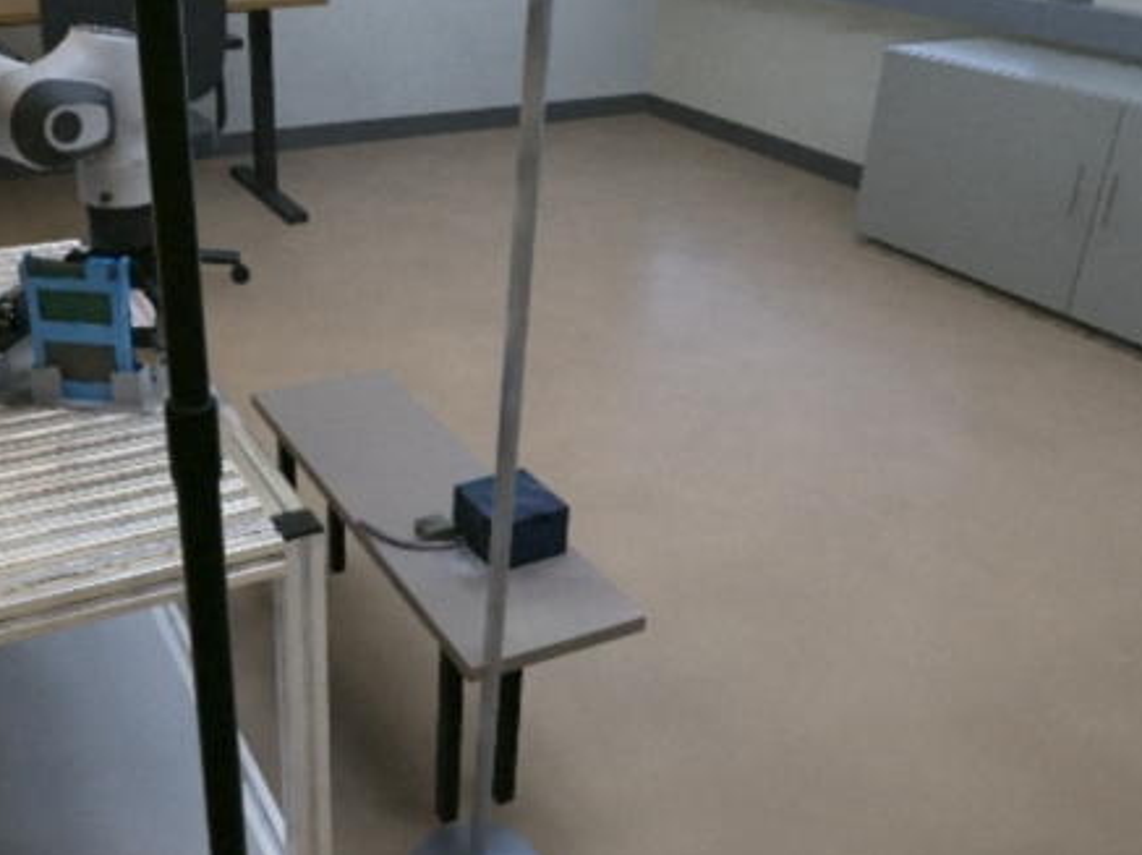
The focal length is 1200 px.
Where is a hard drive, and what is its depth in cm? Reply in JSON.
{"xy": [90, 333], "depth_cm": 128.7}
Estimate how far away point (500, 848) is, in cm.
159.7
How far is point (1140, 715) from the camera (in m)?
1.873
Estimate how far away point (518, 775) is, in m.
1.741
